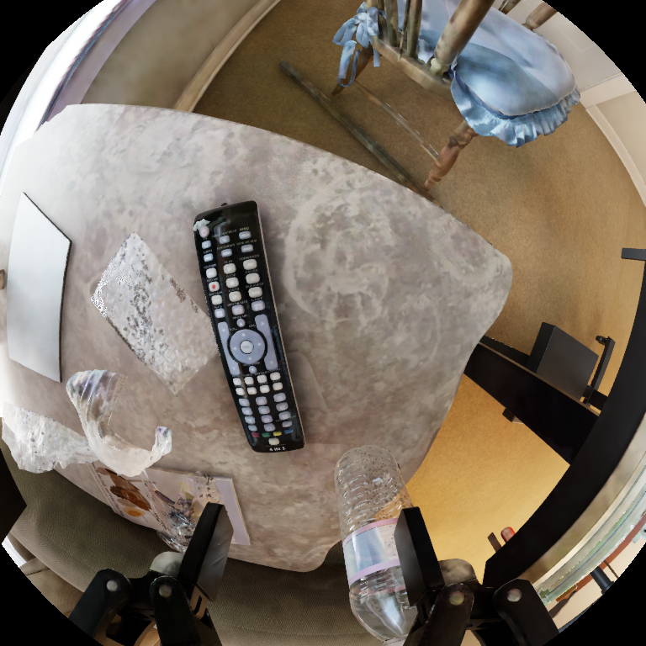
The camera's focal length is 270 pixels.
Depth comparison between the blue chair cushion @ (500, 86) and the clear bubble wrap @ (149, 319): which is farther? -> blue chair cushion
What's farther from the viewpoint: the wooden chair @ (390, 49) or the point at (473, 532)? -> point at (473, 532)
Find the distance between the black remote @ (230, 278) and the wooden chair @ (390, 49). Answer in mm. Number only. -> 488
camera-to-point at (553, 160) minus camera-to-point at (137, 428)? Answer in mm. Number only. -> 437
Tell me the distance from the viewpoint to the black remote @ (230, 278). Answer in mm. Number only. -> 172
